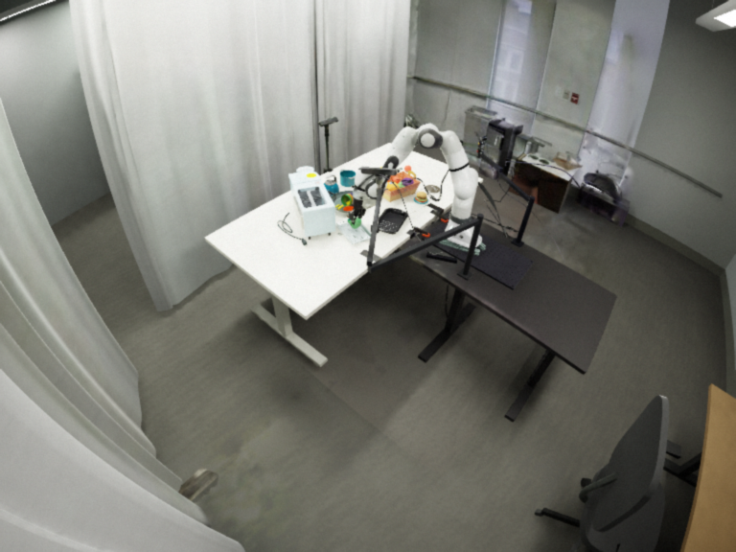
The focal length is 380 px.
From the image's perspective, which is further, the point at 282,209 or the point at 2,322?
the point at 282,209

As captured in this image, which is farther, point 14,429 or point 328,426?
point 328,426

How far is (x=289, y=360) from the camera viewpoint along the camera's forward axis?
2444 millimetres

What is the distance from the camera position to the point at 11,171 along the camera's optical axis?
3.425ft

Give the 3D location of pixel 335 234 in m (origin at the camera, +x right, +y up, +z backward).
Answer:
(-0.186, 0.242, -2.196)

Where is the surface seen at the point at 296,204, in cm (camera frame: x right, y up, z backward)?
(-40.6, 40.6, -211.5)

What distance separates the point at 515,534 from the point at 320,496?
1.086 m

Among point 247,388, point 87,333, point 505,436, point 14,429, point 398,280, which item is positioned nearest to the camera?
point 14,429

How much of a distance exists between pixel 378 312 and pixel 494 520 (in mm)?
1639

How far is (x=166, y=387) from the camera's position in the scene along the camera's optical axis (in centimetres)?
221.3

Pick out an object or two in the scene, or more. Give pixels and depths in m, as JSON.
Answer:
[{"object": "light blue toy oven", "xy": [306, 193], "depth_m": 2.220}]

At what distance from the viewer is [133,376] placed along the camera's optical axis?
2090 mm

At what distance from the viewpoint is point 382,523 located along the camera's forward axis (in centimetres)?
169.8

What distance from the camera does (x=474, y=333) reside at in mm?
2657

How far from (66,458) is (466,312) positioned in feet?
8.546

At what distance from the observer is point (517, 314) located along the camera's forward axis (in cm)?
178.4

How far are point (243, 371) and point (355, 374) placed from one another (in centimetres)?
73.4

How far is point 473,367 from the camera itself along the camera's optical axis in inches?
96.29
